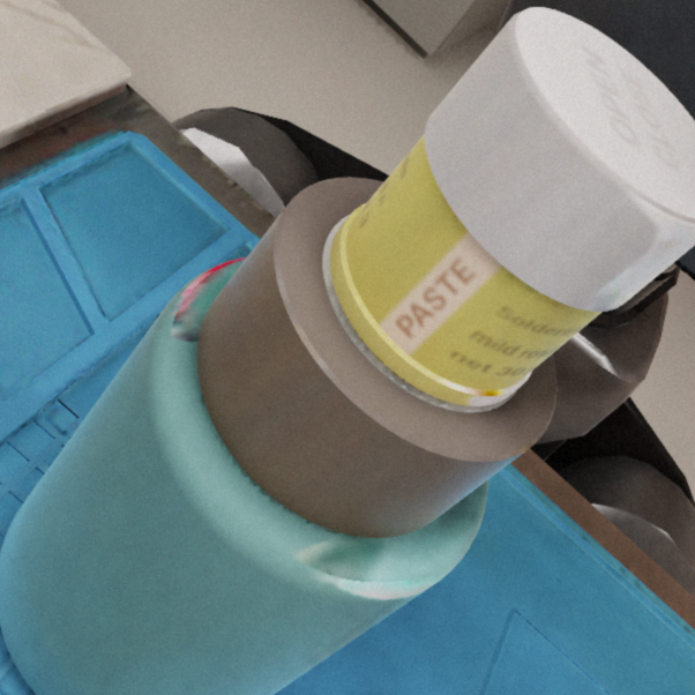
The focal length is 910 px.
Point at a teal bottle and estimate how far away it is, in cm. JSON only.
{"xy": [204, 584], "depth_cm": 12.8}
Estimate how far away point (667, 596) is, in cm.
29.2
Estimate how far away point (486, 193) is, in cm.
10.1
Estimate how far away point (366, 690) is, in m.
0.21
